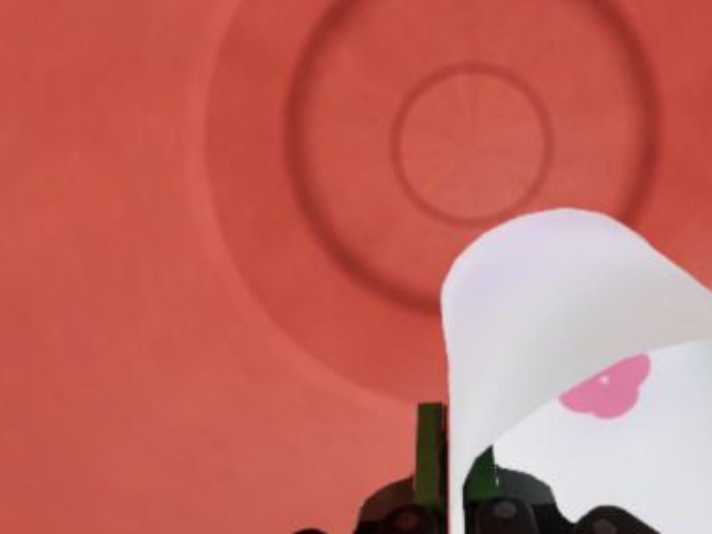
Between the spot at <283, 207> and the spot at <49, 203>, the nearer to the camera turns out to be the spot at <49, 203>.
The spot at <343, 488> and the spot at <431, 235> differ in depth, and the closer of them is the spot at <343, 488>.
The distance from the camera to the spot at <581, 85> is 26.0 centimeters.
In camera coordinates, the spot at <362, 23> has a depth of 27.0 centimeters.
